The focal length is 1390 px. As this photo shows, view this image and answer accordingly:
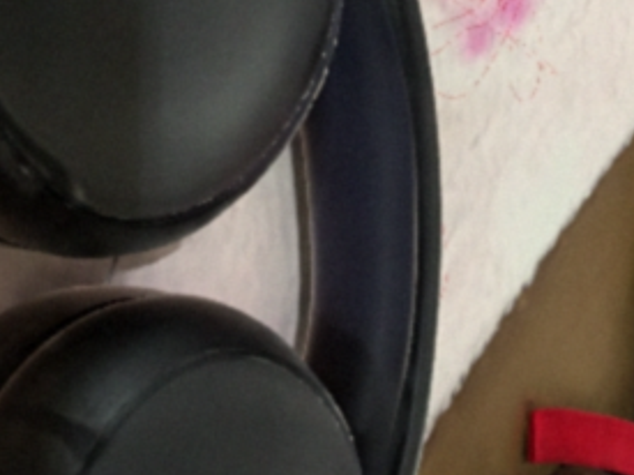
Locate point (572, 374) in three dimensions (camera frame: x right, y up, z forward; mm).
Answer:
(57, -31, 316)

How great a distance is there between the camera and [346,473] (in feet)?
0.644

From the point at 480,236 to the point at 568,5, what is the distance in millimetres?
52

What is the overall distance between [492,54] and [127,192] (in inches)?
4.83

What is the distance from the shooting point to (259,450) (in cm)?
18.3

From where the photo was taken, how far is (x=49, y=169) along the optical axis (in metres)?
0.153

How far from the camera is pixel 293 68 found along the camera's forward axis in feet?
0.585

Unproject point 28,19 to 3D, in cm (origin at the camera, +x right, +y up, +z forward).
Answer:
(-3.1, 2.3, 14.7)

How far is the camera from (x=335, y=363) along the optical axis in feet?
0.713

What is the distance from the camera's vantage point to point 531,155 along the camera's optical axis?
284 mm

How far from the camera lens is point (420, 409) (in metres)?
0.219

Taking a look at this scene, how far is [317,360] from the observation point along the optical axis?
0.220 meters

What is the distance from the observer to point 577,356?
0.317 m

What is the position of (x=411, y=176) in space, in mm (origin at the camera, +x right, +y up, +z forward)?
(14, 9, 213)
